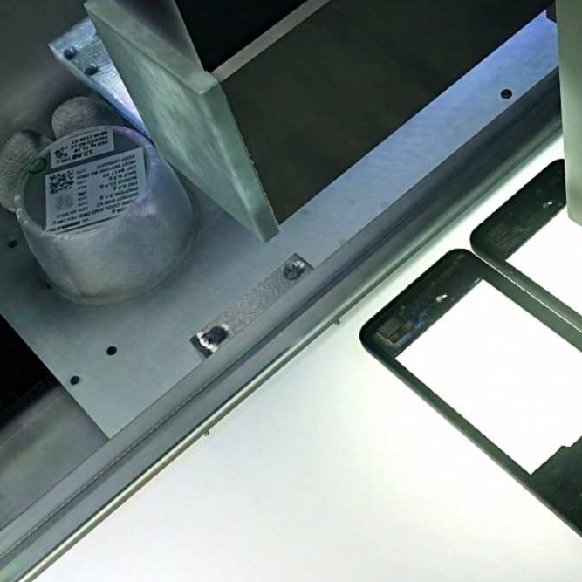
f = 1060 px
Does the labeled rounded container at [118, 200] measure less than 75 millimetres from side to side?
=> No.
